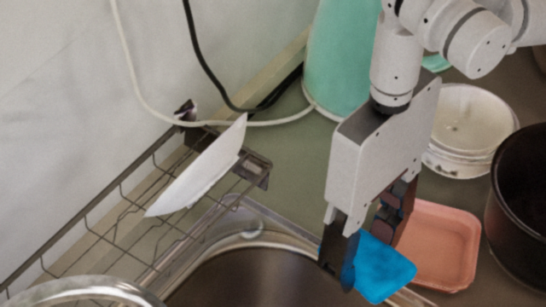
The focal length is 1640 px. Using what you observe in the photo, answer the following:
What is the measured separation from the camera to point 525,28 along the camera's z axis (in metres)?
1.74

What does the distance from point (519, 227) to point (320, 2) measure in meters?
0.44

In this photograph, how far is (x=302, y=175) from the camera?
2.23 m

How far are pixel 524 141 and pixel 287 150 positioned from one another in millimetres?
327

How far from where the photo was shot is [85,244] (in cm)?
205.4

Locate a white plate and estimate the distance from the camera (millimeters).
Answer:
(205, 173), 1969 millimeters

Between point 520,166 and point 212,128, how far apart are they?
0.42 metres

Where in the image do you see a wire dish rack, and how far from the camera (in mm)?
(252, 163), 2122 mm

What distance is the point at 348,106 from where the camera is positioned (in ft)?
7.48

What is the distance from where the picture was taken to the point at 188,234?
2061mm

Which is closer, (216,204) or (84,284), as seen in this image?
(84,284)

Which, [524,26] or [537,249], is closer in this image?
[524,26]

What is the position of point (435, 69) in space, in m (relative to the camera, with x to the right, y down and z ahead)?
(0.231, -0.119, 2.323)

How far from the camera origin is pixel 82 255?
202.3 cm

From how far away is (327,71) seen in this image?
2260mm

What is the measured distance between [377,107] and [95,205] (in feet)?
1.43

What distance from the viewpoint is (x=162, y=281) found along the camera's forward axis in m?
2.08

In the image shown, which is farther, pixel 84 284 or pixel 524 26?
pixel 524 26

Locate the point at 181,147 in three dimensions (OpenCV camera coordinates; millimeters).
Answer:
(-123, -9, 2187)
